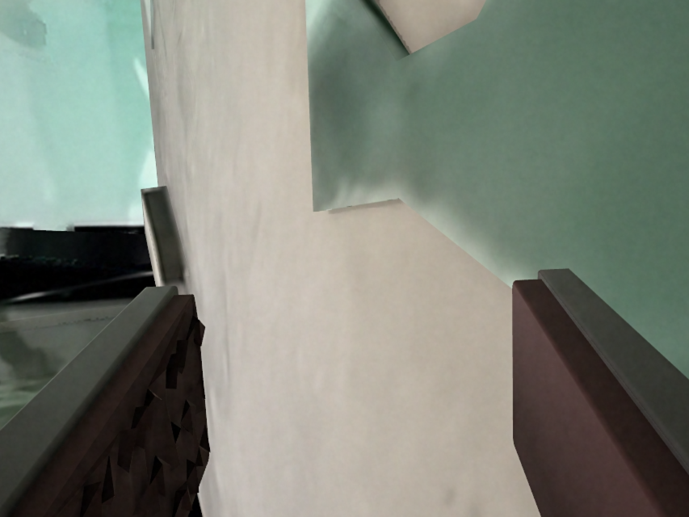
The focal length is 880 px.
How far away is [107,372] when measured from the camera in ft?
0.232

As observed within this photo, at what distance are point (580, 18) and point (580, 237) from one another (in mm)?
38

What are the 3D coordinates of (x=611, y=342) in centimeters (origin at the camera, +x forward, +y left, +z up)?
(7.1, -2.2, -0.7)

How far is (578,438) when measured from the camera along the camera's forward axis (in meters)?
0.065

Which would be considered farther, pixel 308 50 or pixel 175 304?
pixel 308 50

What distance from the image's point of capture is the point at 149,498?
0.071 m

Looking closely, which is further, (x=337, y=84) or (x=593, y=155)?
(x=337, y=84)

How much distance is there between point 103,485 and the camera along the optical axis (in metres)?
0.061

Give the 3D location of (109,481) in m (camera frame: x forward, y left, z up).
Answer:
(0.061, 0.016, -0.015)

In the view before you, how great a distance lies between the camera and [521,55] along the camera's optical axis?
0.169 m

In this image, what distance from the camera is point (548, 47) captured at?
0.523ft

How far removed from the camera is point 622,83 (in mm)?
139

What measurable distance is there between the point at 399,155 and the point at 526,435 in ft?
0.527

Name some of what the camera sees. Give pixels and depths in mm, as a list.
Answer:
- small grey rectangular block (164, 255): 935 mm

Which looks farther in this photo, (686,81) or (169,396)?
(686,81)

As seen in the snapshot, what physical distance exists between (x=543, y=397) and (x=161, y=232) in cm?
91.6

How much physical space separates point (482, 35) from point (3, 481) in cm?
15.2

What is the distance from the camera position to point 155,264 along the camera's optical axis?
37.14 inches
